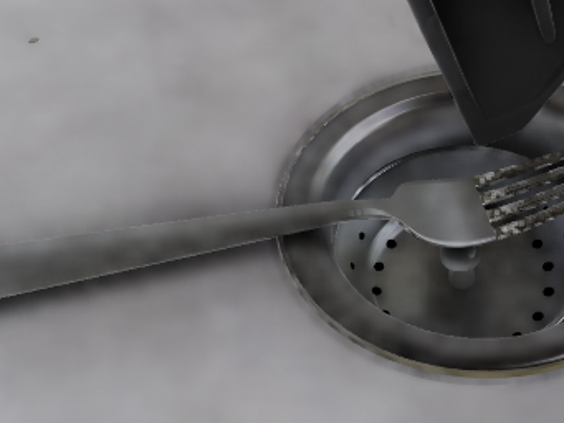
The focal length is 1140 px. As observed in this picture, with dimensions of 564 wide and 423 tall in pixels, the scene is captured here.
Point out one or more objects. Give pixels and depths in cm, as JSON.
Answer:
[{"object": "utensil", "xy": [27, 270], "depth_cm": 32.1}]

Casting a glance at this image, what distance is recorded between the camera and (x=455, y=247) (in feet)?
1.091

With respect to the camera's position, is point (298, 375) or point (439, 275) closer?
point (298, 375)

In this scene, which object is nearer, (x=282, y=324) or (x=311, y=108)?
(x=282, y=324)

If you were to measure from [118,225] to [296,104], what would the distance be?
7.0 centimetres

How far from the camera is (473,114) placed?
0.266m

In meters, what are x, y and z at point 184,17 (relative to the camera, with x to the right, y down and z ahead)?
(-0.034, -0.067, 0.393)

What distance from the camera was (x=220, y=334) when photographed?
310 millimetres

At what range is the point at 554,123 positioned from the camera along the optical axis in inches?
13.87

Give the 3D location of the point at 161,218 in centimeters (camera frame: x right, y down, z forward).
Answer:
(-3.6, 0.2, 33.7)

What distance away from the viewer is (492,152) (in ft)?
1.195

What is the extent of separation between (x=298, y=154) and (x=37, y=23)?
0.376 feet

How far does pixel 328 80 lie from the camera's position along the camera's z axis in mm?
368

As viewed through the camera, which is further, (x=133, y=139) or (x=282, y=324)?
(x=133, y=139)

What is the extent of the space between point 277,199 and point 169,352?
61 mm

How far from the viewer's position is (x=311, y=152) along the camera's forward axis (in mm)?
349

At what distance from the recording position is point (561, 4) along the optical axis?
9.56 inches
